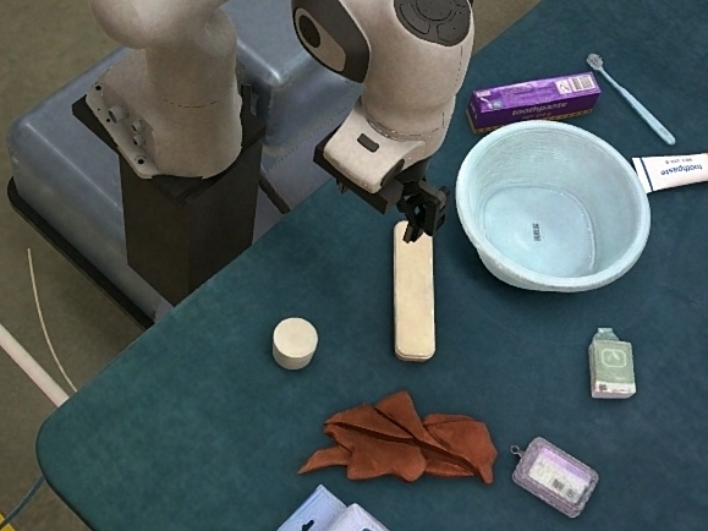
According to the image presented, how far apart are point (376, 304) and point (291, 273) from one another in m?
0.117

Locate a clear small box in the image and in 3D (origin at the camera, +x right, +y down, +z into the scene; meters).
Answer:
[561, 491], at (0.248, 0.270, 1.385)

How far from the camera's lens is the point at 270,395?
1422 mm

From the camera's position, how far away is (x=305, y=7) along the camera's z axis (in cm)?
103.2

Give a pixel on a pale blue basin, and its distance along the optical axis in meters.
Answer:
(549,237), 1.580 meters

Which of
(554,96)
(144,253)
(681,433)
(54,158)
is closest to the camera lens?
(681,433)

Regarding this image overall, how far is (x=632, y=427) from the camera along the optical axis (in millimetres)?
1465

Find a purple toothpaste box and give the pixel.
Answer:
(563, 104)

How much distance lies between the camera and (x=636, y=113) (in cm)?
171.1

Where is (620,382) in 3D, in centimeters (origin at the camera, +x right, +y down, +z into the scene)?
(33.8, 14.8, 146.9)

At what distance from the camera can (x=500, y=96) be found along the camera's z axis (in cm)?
162.9

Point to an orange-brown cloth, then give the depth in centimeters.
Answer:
[400,434], 139.1 centimeters

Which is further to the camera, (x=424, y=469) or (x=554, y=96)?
(x=554, y=96)

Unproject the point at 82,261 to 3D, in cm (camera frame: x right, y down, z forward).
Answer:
(-49.2, -0.8, 209.5)

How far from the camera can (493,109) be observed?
1615 millimetres

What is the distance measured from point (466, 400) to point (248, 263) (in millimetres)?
331

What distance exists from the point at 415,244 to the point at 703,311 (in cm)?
40.2

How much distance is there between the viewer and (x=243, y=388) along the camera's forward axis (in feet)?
4.664

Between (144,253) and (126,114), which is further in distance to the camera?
(144,253)

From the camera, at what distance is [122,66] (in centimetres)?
151.8

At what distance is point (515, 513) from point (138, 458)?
0.454 metres
